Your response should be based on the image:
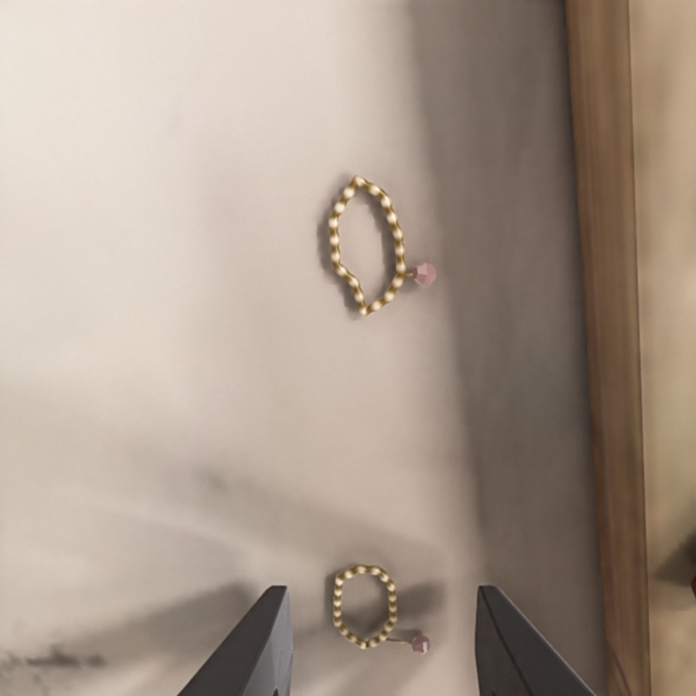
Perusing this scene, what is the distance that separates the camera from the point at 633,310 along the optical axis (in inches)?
2.83

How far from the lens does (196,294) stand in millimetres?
94

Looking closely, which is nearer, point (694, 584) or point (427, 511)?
point (694, 584)

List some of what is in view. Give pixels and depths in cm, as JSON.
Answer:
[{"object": "gold ring", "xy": [419, 648], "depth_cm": 11.2}]

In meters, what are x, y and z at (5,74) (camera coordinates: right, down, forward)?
(-0.045, -0.036, 0.085)

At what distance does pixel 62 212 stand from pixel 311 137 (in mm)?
37

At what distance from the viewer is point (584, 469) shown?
10.2cm

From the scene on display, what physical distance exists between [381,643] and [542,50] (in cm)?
10.0

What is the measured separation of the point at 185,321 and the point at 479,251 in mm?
44

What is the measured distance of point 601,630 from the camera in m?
0.113

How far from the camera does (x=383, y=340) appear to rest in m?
0.096

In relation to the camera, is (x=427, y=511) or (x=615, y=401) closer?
(x=615, y=401)

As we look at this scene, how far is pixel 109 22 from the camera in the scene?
82 millimetres

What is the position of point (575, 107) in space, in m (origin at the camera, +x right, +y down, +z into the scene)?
(0.029, -0.031, 0.081)

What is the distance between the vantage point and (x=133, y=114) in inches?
3.37

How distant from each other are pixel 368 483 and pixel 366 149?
0.172ft

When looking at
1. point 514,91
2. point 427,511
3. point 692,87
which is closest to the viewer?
point 692,87

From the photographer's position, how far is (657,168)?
2.55 inches
